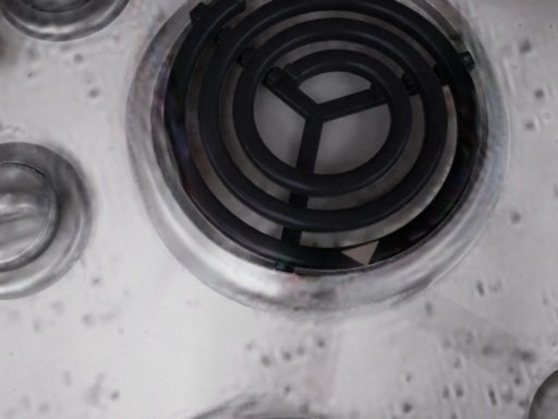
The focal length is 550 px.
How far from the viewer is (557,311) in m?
0.18

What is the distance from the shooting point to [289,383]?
17.4cm

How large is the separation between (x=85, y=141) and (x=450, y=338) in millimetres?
142

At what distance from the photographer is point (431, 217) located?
0.557 feet

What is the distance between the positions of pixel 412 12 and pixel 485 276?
0.09 m

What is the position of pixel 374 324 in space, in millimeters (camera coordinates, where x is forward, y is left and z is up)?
(179, -31, -38)

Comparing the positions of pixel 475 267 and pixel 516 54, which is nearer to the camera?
pixel 475 267

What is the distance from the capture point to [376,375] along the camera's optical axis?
175 mm

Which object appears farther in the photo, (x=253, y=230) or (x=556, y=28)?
(x=556, y=28)

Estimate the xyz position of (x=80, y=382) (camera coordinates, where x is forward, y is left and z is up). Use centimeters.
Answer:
(17.3, 6.3, -5.5)

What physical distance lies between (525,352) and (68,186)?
160mm

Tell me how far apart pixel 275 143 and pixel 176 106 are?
0.04m

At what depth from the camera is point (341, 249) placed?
16.7 cm

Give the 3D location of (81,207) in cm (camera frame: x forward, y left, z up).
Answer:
(18.2, 6.6, 0.1)

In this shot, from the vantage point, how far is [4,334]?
0.18 m

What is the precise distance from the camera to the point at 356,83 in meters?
0.20

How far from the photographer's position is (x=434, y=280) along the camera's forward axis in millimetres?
180

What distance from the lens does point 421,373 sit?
0.576 ft

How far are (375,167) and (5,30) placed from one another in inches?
5.76

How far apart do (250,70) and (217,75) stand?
0.01m

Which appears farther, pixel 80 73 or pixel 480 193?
pixel 80 73
